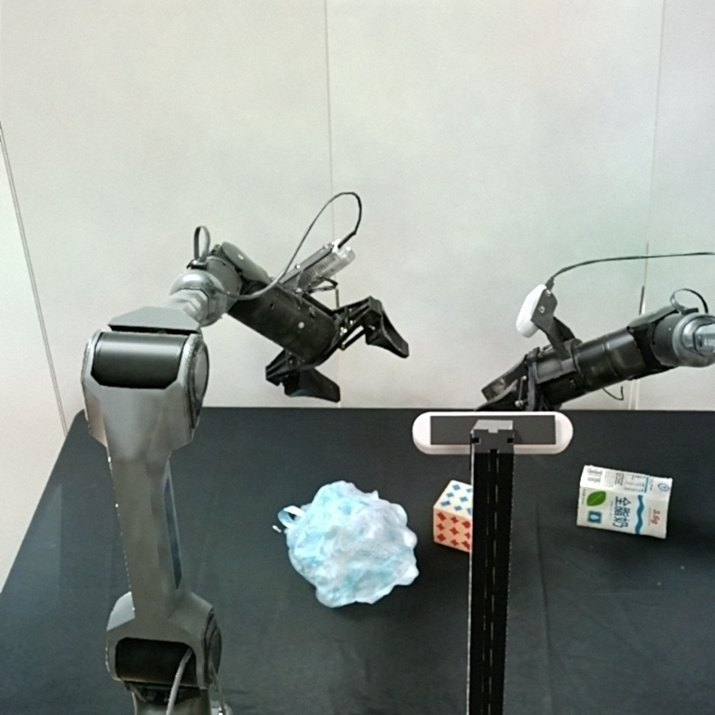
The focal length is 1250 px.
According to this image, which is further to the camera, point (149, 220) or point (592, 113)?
point (149, 220)

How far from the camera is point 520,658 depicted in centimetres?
137.8

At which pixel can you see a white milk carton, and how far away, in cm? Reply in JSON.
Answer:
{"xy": [600, 504], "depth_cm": 152.8}

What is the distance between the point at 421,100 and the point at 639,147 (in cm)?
27.5

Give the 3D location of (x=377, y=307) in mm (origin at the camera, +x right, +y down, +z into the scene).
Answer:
(22, -54, 1345)

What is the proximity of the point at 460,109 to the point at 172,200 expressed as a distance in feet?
1.285

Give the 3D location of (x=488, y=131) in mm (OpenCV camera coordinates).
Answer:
(162, -279, 1544)

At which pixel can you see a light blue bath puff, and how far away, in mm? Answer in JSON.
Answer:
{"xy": [347, 564], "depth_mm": 1418}

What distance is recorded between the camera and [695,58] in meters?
1.472

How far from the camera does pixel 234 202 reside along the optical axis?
5.325ft

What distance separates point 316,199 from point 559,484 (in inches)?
19.14

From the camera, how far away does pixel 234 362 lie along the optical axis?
176.1 centimetres

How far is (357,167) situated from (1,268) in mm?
518

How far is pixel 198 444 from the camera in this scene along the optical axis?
172.1cm

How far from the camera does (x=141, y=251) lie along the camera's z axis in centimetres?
167.1

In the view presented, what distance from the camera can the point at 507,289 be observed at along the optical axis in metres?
1.664

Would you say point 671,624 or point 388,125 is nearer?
point 671,624

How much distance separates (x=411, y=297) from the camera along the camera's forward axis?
168.3 cm

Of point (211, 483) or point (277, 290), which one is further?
point (211, 483)
